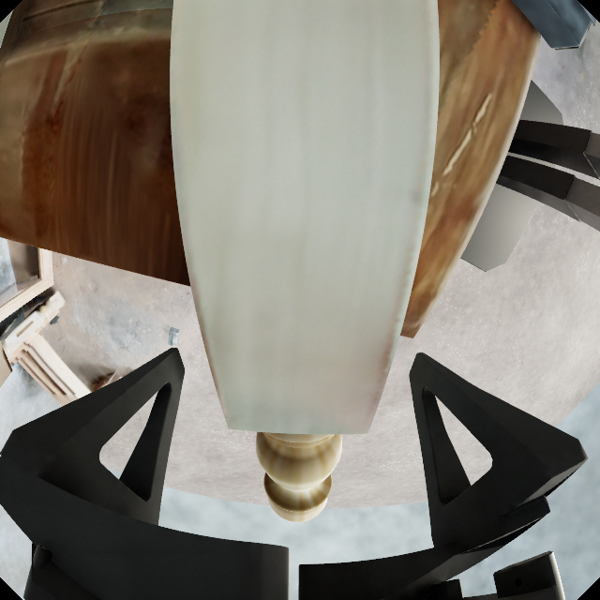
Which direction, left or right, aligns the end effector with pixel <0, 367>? left
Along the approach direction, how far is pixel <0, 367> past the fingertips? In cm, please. 1.9
